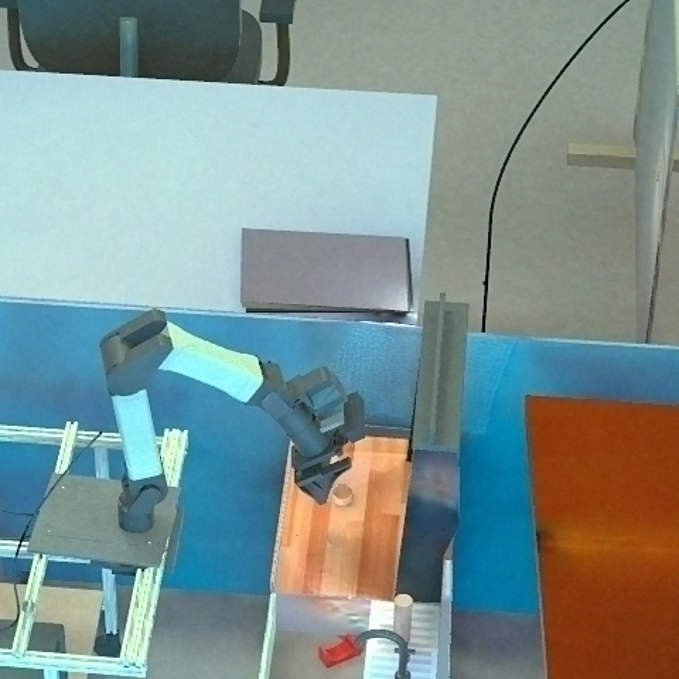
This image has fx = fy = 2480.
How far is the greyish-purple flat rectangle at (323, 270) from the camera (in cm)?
449.6
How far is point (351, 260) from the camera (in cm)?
451.5
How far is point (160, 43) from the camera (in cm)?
511.0
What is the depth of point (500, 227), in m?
5.734
